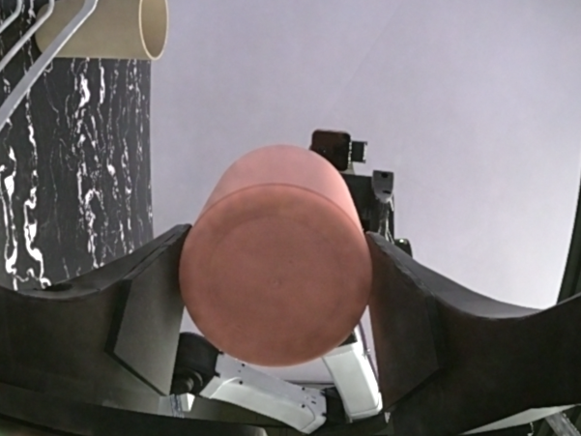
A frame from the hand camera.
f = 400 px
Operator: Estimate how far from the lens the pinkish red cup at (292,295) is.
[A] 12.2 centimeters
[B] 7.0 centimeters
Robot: A
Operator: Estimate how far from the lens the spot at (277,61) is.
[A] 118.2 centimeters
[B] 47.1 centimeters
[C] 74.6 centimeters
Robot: C
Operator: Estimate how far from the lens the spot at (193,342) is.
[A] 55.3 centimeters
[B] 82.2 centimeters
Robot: A
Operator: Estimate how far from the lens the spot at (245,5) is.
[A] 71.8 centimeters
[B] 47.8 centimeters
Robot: A
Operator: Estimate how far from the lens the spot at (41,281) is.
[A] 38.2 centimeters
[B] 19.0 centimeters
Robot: A
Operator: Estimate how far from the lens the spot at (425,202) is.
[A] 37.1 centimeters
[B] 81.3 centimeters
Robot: B
